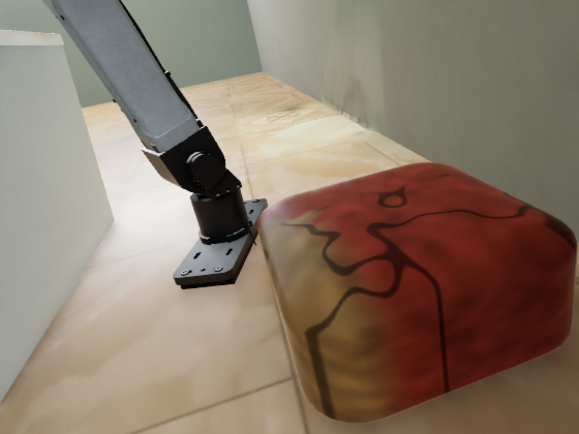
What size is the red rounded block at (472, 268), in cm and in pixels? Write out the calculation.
Actual size ≈ 19.8 cm
Endpoints: (282, 322), (576, 240)
Size in pixels = sqrt((576 - 282)^2 + (322 - 240)^2) = 305 px
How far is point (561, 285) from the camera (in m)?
0.268
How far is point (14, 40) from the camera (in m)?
0.458
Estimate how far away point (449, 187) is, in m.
0.360
